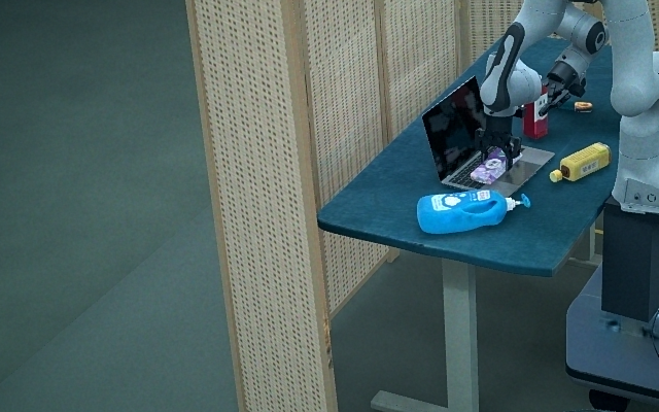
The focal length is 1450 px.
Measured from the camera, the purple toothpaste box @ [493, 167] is 408 centimetres away.
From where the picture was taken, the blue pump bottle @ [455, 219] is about 383 centimetres away.
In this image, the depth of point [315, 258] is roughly 372 centimetres.
